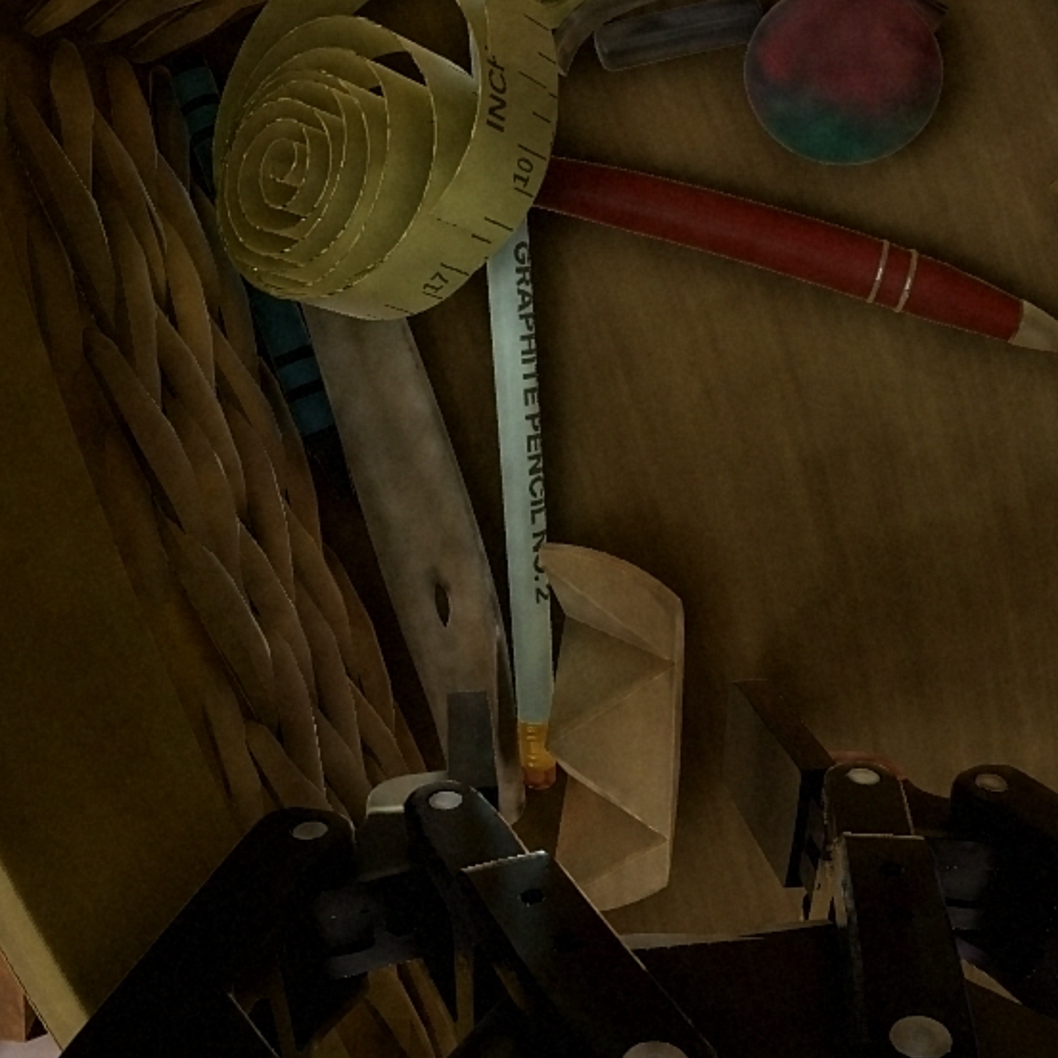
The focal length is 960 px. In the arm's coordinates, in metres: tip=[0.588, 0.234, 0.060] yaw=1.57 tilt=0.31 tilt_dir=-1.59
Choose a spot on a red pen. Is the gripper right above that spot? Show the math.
Red pen: at (600, 200)
Where the gripper would land: (619, 695)
Offset right in the image: about -0.003 m
Offset up in the image: about 0.094 m
Image right, in the arm's axes = (cos(yaw), sin(yaw)) = (cos(1.57), sin(1.57)) = (0.001, 1.000)
Image up, in the arm's axes = (-sin(yaw), cos(yaw)) = (-1.000, 0.001)
Move = offset right * image right + offset up * image up = -0.003 * (0.001, 1.000) + 0.094 * (-1.000, 0.001) = (-0.094, -0.003) m
Target = tip + move = (0.588, 0.234) + (-0.094, -0.003) = (0.494, 0.231) m
Length of the move = sqrt((-0.094)^2 + (-0.003)^2) = 0.094 m
Lined up (within 0.02 m)? 0.094 >= 0.02, so no
